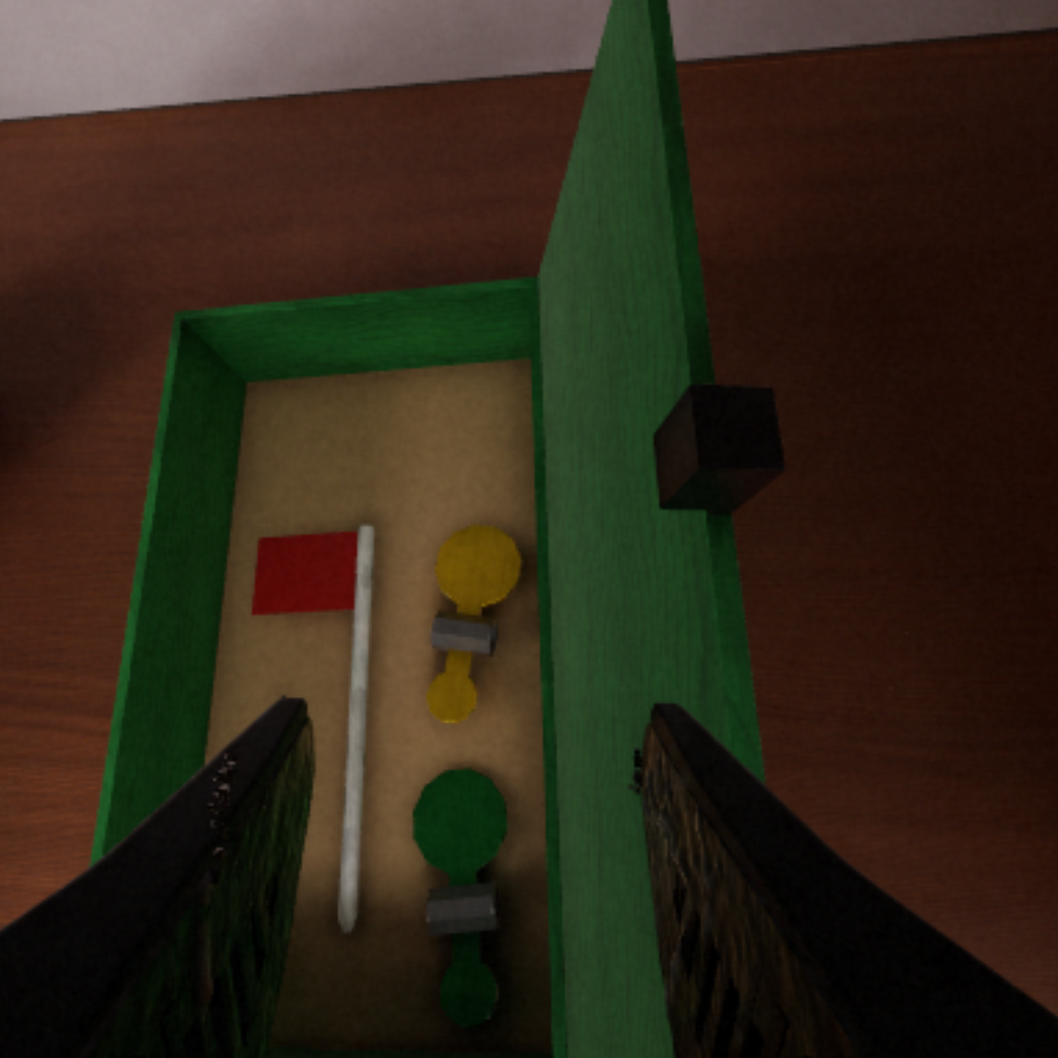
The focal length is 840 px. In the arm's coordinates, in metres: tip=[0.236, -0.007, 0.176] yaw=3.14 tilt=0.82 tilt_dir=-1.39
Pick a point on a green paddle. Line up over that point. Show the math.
Green paddle: pixel (458, 840)
Where the gripper would land: (585, 761)
Error right in the image ≈ -0.067 m
Error up in the image ≈ -0.033 m
Image right, in the arm's axes = (cos(yaw), sin(yaw)) = (cos(3.14), sin(3.14)) = (-1.000, 0.002)
Image up, in the arm's axes = (-sin(yaw), cos(yaw)) = (-0.002, -1.000)
Move = error right · image right + error up · image up = -0.067 · (-1.000, 0.002) + (-0.033) · (-0.002, -1.000) = (0.067, 0.033) m
Target = tip + move = (0.236, -0.007) + (0.067, 0.033) = (0.303, 0.026) m
Length of the move = √(0.067² + 0.033²) = 0.075 m
Lined up to begin with (within 0.02 m)? 0.075 ≥ 0.02, so no
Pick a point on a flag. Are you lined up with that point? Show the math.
Flag: pixel (339, 569)
Where the gripper would land: (585, 761)
Error right in the image ≈ -0.137 m
Error up in the image ≈ 0.095 m
Image right, in the arm's axes = (cos(yaw), sin(yaw)) = (cos(3.14), sin(3.14)) = (-1.000, 0.002)
Image up, in the arm's axes = (-sin(yaw), cos(yaw)) = (-0.002, -1.000)
Move = error right · image right + error up · image up = -0.137 · (-1.000, 0.002) + 0.095 · (-0.002, -1.000) = (0.137, -0.095) m
Target = tip + move = (0.236, -0.007) + (0.137, -0.095) = (0.373, -0.102) m
Length of the move = √(0.137² + (-0.095)²) = 0.167 m
Lined up (within 0.02 m)? 0.167 ≥ 0.02, so no
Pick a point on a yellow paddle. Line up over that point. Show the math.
Yellow paddle: pixel (483, 552)
Where the gripper would land: (585, 761)
Error right in the image ≈ -0.059 m
Error up in the image ≈ 0.102 m
Image right, in the arm's axes = (cos(yaw), sin(yaw)) = (cos(3.14), sin(3.14)) = (-1.000, 0.002)
Image up, in the arm's axes = (-sin(yaw), cos(yaw)) = (-0.002, -1.000)
Move = error right · image right + error up · image up = -0.059 · (-1.000, 0.002) + 0.102 · (-0.002, -1.000) = (0.059, -0.102) m
Target = tip + move = (0.236, -0.007) + (0.059, -0.102) = (0.295, -0.109) m
Length of the move = √(0.059² + (-0.102)²) = 0.118 m
Lined up to begin with (within 0.02 m)? 0.118 ≥ 0.02, so no
